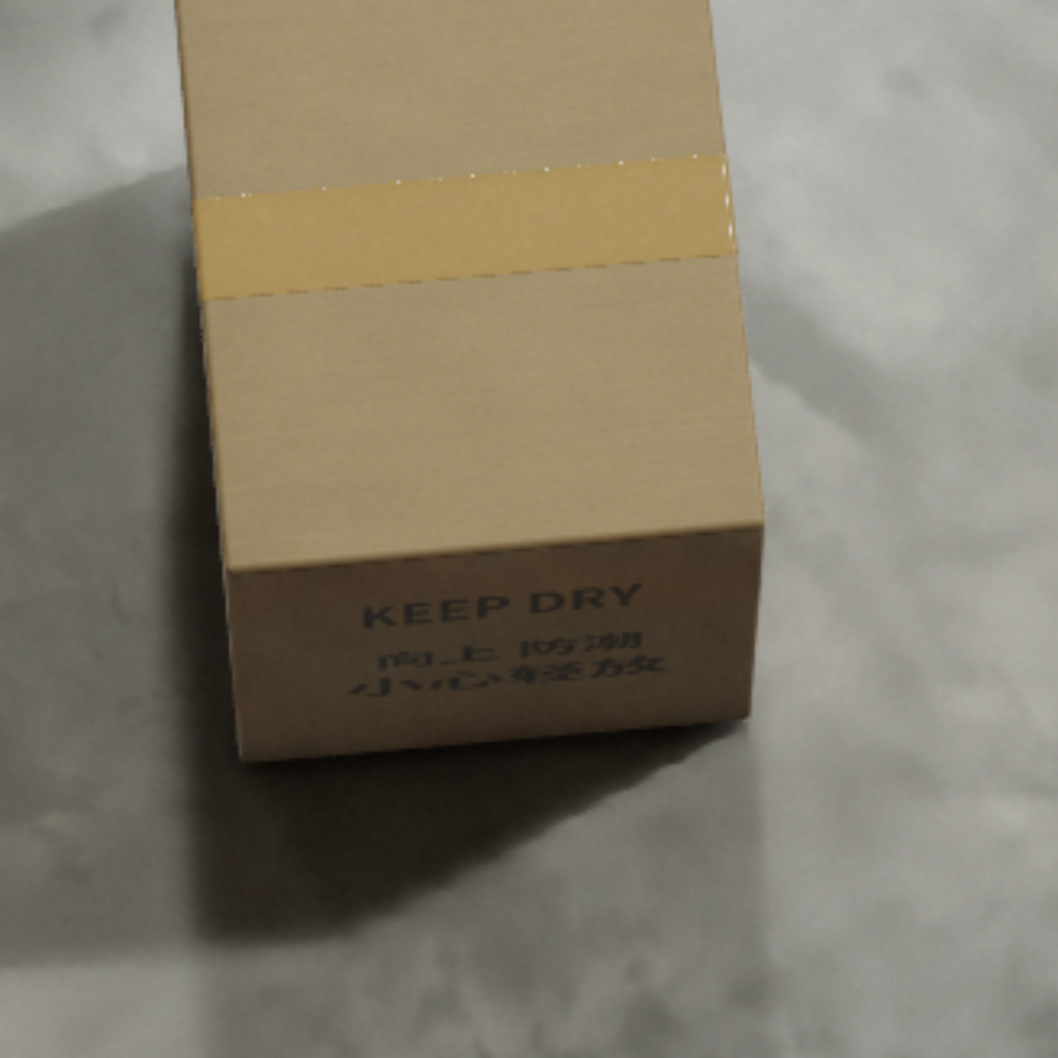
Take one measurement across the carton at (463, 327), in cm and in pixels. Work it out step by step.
Real size ~ 23.5 cm
Edges: (203, 350), (741, 303)
Apparent size = sqrt((741 - 203)**2 + (350 - 303)**2) = 540 px
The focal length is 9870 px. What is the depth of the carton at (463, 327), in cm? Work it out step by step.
Distance from the camera = focal length * real size / apparent size = 9870 * 23.5 / 540 = 429.5 cm
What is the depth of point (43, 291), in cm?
459.0
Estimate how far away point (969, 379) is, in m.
4.566
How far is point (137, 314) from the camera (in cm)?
458.6
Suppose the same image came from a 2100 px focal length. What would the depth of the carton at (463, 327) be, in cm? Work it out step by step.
Distance from the camera = focal length * real size / apparent size = 2100 * 23.5 / 540 = 91.4 cm
